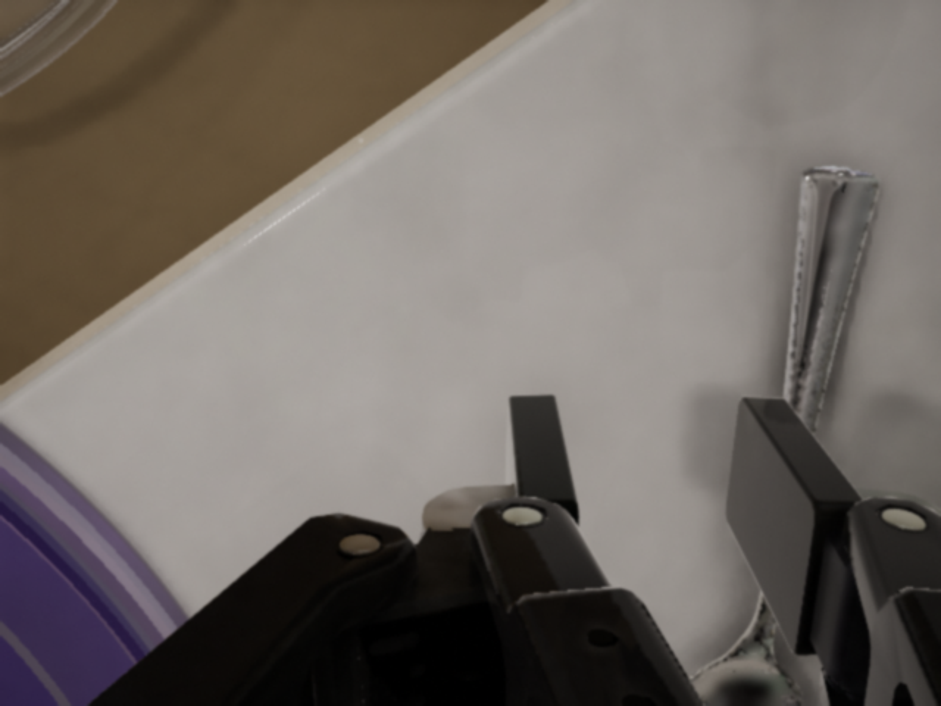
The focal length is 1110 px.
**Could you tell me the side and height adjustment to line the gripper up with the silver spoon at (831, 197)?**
Move 1.7 inches to the right and 1.2 inches up to align with the silver spoon at (831, 197).

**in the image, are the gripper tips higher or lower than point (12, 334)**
The gripper tips are lower in the image.

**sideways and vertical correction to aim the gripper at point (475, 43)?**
Just 0.7 inches to the left and 1.7 inches up.

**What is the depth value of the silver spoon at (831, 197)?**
8.1 inches.

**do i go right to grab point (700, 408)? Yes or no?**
yes

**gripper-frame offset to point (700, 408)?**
In the end effector's own frame, reaching point (700, 408) takes a move of 0.9 inches to the right, 0.6 inches down and 2.0 inches forward.

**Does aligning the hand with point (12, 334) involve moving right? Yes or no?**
no

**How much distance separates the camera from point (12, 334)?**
About 17.1 inches from the camera.

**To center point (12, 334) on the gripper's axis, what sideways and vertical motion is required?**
To line the gripper up with point (12, 334) in its own frame, it should move 7.9 inches to the left and 2.7 inches down.

